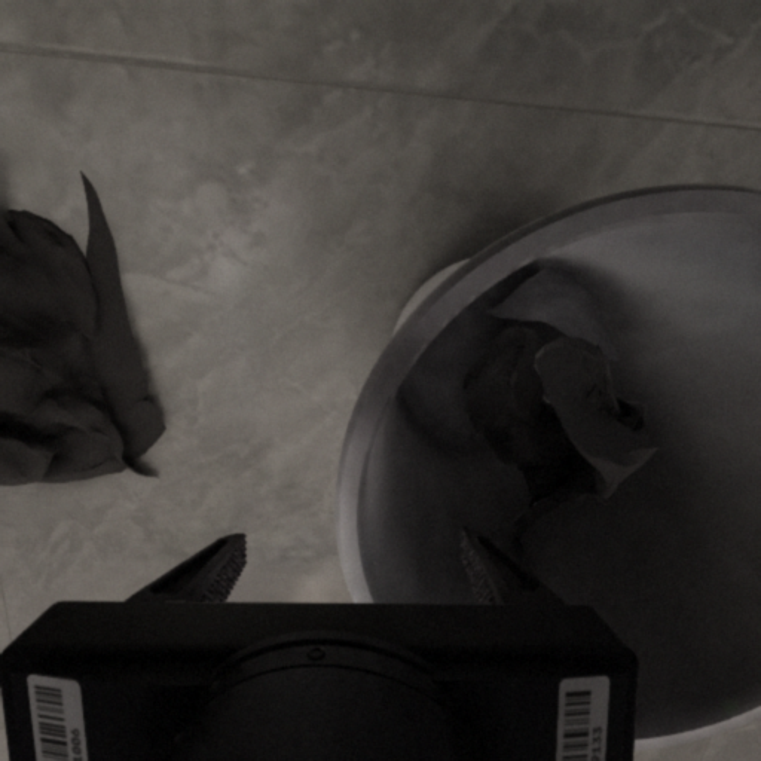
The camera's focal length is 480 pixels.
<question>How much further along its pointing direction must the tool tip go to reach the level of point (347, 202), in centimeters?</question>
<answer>About 22.2 cm</answer>
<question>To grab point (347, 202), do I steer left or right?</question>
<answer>Left</answer>
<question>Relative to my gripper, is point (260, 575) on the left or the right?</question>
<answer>Left</answer>
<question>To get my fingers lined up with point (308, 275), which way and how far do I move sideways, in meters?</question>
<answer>Left by 0.049 m</answer>
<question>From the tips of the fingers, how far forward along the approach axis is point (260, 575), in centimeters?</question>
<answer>About 28.3 cm</answer>
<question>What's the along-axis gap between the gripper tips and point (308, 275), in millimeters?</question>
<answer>About 232 mm</answer>
